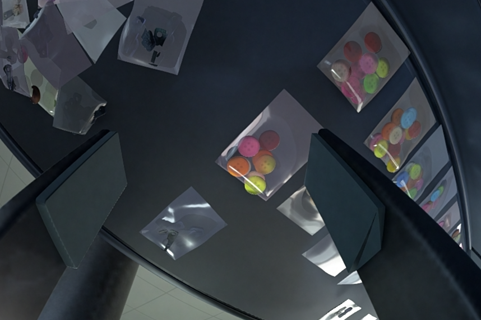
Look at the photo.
Determine the lateral and vertical displacement of the end effector required to align it with the packet @ (172,19) in the gripper frame.
[1] left by 2.9 cm; down by 5.6 cm [2] left by 2.9 cm; up by 5.6 cm [3] right by 2.9 cm; down by 5.6 cm [4] right by 2.9 cm; up by 5.6 cm

2

Determine the lateral and vertical displacement of the end effector required to align it with the spot at pixel (218,3) in the gripper frame.
[1] right by 0.0 cm; up by 6.7 cm [2] right by 0.0 cm; down by 6.7 cm

1

Determine the lateral and vertical displacement of the end effector required to align it with the spot at pixel (218,205) in the gripper frame.
[1] right by 0.1 cm; up by 8.1 cm [2] right by 0.1 cm; down by 8.1 cm

2

